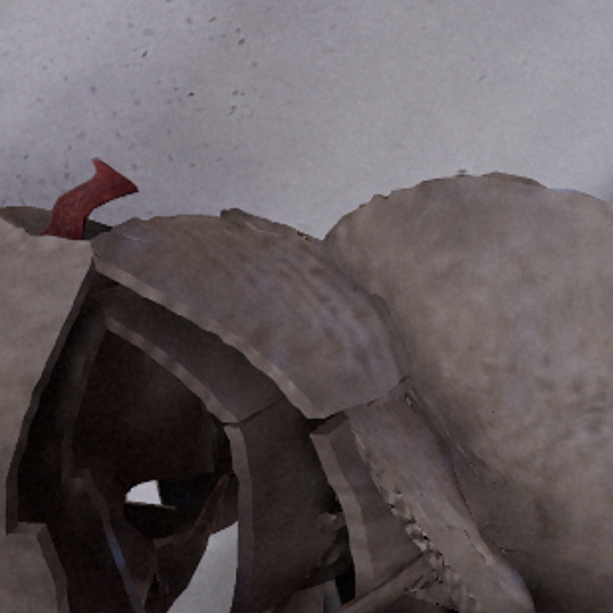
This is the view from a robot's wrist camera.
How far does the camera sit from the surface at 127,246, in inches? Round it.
5
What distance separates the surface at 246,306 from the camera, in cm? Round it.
14
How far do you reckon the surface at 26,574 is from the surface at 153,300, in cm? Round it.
4
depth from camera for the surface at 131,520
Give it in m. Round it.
0.20
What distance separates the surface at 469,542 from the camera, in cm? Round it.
14
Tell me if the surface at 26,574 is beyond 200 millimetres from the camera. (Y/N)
N.
